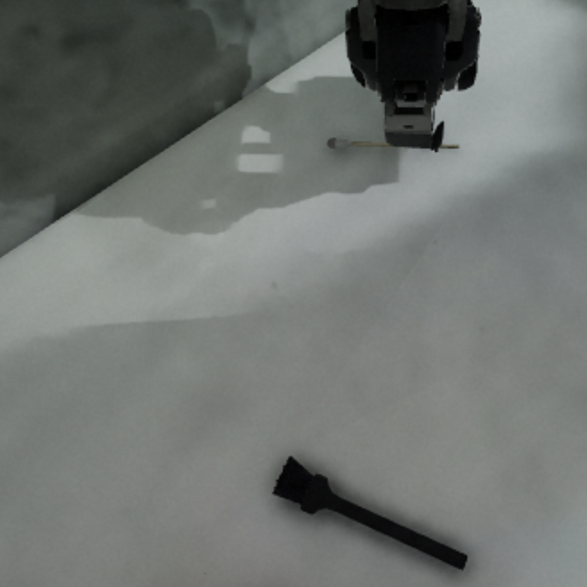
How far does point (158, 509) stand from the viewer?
291 mm

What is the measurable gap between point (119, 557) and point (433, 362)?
14.7cm

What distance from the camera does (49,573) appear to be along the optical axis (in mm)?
287

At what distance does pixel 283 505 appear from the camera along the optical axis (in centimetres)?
28.3

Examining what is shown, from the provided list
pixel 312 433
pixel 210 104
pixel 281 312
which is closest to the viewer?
pixel 312 433

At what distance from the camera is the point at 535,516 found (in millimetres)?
266

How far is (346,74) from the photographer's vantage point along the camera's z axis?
0.375 meters

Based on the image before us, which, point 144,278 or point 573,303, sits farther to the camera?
point 144,278

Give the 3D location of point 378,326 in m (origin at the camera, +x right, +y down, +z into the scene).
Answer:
(0.038, 0.014, 0.309)

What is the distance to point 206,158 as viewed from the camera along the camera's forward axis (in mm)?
364

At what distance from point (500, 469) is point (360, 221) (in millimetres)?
129

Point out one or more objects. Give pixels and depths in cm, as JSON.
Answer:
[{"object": "small black brush", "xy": [314, 496], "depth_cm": 27.7}]

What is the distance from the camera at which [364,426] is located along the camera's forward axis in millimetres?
291

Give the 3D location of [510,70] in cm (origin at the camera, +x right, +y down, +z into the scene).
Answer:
(12.0, -12.3, 36.0)

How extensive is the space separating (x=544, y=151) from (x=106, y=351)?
0.233 m

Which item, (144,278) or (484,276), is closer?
(484,276)

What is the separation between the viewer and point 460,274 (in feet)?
1.027

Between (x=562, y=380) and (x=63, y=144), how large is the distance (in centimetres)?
25.6
